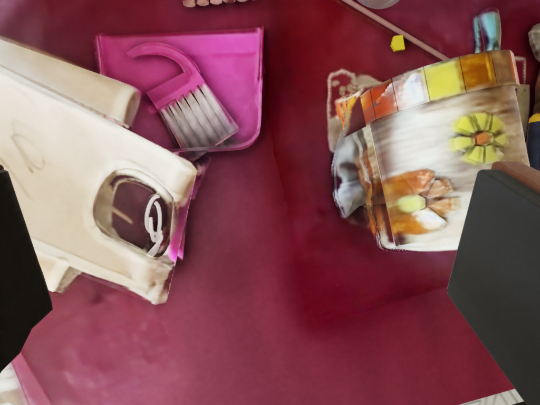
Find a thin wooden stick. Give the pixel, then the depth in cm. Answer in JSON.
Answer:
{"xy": [348, 1], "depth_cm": 34.6}

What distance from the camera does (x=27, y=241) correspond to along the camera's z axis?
0.202ft

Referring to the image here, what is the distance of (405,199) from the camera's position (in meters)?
0.281

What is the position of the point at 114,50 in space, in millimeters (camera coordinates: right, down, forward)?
(-139, -135, 339)

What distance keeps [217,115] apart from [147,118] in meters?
0.065

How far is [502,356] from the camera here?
5.6 cm

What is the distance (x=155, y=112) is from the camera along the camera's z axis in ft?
1.122

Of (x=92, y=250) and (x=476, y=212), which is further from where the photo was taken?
(x=92, y=250)

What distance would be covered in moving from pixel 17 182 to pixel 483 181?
1.058ft

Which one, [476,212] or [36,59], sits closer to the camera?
[476,212]

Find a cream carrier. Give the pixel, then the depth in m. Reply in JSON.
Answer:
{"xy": [57, 184], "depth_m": 0.294}

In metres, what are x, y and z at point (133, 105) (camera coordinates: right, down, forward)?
(-0.113, -0.081, 0.316)

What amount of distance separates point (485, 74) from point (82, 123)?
287mm

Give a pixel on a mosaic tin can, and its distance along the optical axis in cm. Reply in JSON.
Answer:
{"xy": [451, 99], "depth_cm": 25.1}

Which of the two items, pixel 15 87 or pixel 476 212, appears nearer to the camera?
pixel 476 212

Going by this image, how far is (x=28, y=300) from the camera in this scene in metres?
0.062

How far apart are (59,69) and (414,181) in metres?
0.284

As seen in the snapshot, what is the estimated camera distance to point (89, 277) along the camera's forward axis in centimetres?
30.7

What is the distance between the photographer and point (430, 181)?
261mm

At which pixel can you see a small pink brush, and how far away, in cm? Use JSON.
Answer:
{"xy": [217, 124], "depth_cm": 32.8}

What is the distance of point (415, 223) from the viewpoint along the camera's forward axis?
278 millimetres
